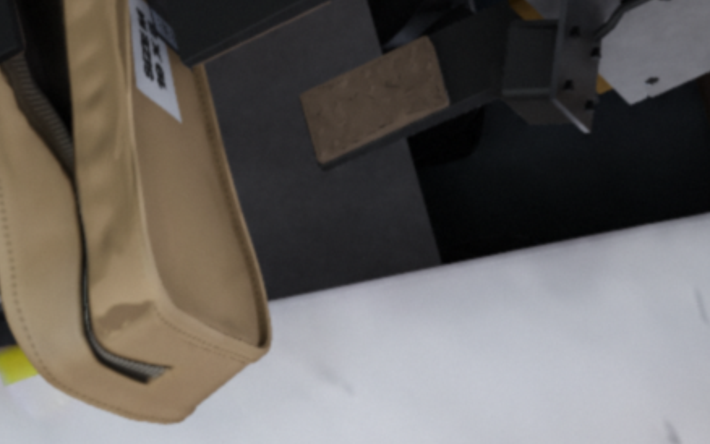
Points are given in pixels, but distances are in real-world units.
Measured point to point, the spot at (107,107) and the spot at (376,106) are 8.9 cm apart.
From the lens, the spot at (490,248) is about 186.6 cm away.
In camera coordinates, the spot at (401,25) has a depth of 190.9 cm.
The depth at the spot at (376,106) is 92.0 cm.
